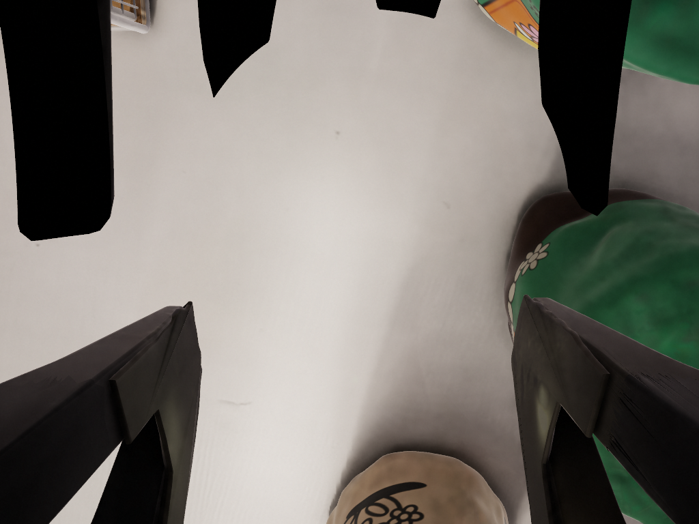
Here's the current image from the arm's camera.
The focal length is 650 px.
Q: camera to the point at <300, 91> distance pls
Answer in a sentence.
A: Seen from the camera, the point at <300, 91> lies at a depth of 32.6 centimeters.
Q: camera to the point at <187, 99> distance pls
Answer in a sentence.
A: Seen from the camera, the point at <187, 99> lies at a depth of 33.0 centimeters.
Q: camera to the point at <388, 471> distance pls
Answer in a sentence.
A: Seen from the camera, the point at <388, 471> lies at a depth of 36.2 centimeters.
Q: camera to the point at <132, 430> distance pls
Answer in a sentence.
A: Seen from the camera, the point at <132, 430> lies at a depth of 7.4 centimeters.
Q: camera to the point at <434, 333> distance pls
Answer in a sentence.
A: Seen from the camera, the point at <434, 333> lies at a depth of 35.9 centimeters.
